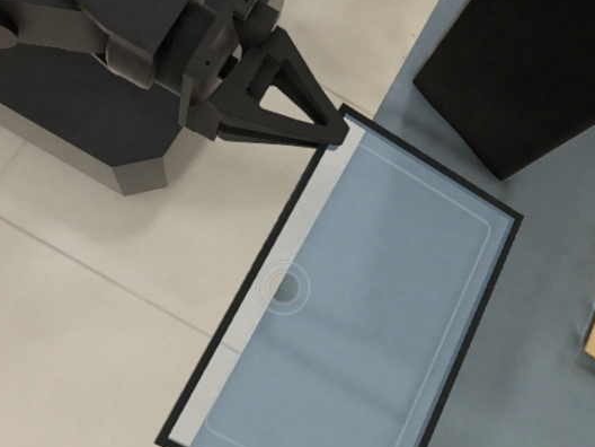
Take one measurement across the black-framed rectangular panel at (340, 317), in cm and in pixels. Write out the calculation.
Real span ≈ 15.1 cm
Edge pixels: (246, 272), (457, 375)
Span in the image = √((457 − 246)² + (375 − 272)²) = 235 px
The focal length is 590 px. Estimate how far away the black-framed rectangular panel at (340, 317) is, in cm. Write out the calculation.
Distance = focal length × real span ÷ span in the image = 590 × 15.1 ÷ 235 = 37.9 cm
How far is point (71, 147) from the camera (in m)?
1.031
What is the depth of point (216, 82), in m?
1.124
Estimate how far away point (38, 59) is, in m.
1.027
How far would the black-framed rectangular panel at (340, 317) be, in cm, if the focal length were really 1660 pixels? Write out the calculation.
Distance = focal length × real span ÷ span in the image = 1660 × 15.1 ÷ 235 = 106.7 cm
